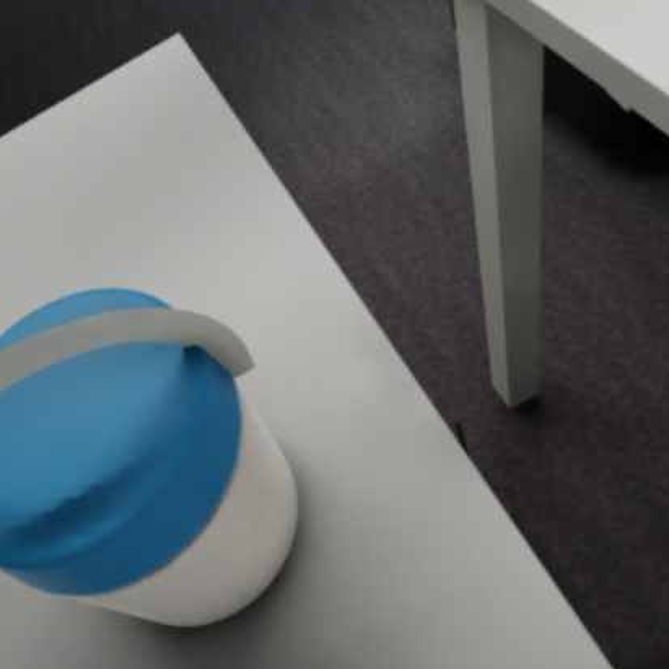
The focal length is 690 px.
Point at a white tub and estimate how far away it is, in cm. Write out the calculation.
Position in the image: (114, 438)
Edge pixels: (53, 593), (162, 301)
Size in the image = sqrt((162 - 53)^2 + (593 - 301)^2) = 312 px
Physical size ≈ 9.7 cm
Depth = focal length * physical size / size in the image = 690 * 9.7 / 312 = 21.5 cm
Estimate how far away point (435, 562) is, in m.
0.273
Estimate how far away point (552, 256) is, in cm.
118.7
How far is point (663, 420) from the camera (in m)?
0.994
